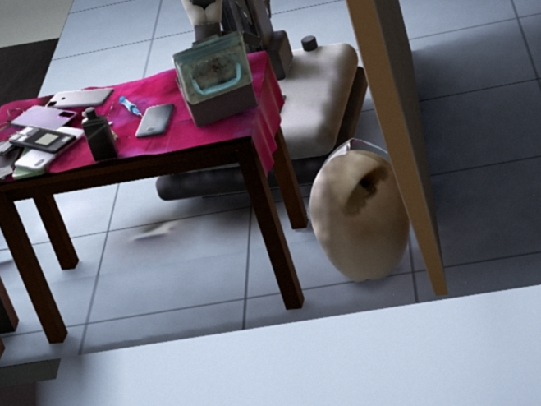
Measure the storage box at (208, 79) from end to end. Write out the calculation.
Physical size ≈ 15.3 cm
Opposite edges: (179, 90), (249, 65)
Size in the image = sqrt((249 - 179)^2 + (90 - 65)^2) = 74 px
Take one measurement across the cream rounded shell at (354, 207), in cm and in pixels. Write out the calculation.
Physical size ≈ 29.4 cm
Opposite edges: (335, 149), (378, 279)
Size in the image = sqrt((378 - 335)^2 + (279 - 149)^2) = 137 px
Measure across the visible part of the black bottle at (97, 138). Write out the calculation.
Physical size ≈ 5.5 cm
Opposite edges: (87, 142), (112, 134)
Size in the image = sqrt((112 - 87)^2 + (142 - 134)^2) = 26 px
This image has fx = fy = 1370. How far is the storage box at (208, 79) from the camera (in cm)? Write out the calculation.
Depth = focal length * physical size / size in the image = 1370 * 15.3 / 74 = 283.3 cm
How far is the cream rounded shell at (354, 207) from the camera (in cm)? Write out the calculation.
Depth = focal length * physical size / size in the image = 1370 * 29.4 / 137 = 294.0 cm
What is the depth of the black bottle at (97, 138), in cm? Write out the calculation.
Depth = focal length * physical size / size in the image = 1370 * 5.5 / 26 = 289.8 cm
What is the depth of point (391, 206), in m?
2.891
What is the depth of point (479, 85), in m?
3.615
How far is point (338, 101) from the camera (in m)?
3.384
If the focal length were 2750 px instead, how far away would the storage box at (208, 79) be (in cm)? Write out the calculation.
Depth = focal length * physical size / size in the image = 2750 * 15.3 / 74 = 568.6 cm
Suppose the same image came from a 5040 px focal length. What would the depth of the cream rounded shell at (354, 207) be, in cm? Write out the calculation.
Depth = focal length * physical size / size in the image = 5040 * 29.4 / 137 = 1081.6 cm
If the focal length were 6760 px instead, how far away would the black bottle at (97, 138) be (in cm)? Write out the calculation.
Depth = focal length * physical size / size in the image = 6760 * 5.5 / 26 = 1430.0 cm
